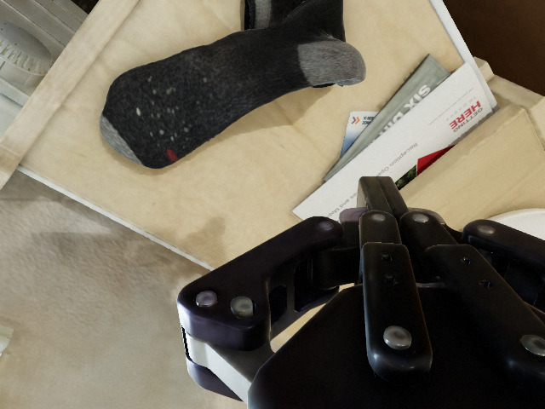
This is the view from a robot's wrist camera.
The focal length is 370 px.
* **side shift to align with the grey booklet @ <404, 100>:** Right by 6.0 cm.
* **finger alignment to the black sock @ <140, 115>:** Left by 15.7 cm, up by 0.4 cm.
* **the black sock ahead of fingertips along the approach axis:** 11.8 cm.
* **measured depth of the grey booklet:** 35.6 cm.
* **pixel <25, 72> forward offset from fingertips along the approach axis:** 21.4 cm.
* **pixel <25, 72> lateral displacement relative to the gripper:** Left by 31.3 cm.
